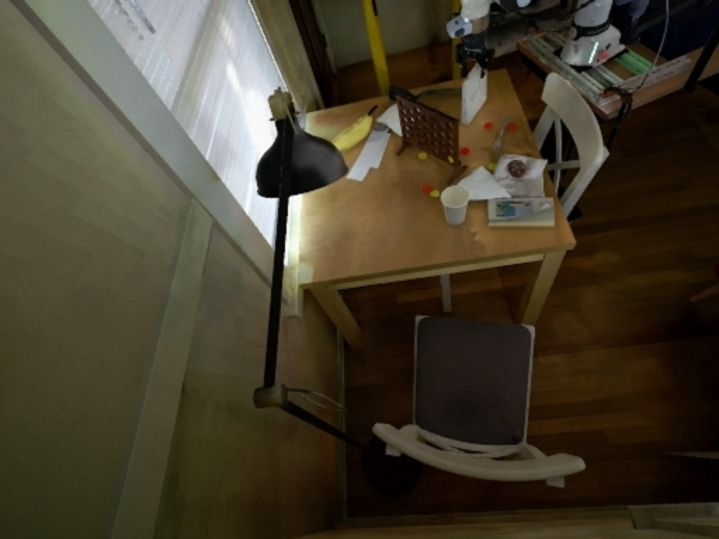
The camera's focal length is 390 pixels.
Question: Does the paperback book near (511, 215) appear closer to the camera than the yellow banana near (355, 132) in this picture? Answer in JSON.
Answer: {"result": true}

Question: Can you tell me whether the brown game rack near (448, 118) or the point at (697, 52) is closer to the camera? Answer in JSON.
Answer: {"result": "brown game rack near (448, 118)"}

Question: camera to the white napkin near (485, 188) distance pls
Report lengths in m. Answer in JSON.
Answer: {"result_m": 1.31}

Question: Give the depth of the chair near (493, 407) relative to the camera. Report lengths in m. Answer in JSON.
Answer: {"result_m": 1.22}

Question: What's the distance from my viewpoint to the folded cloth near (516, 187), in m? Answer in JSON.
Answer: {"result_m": 1.29}

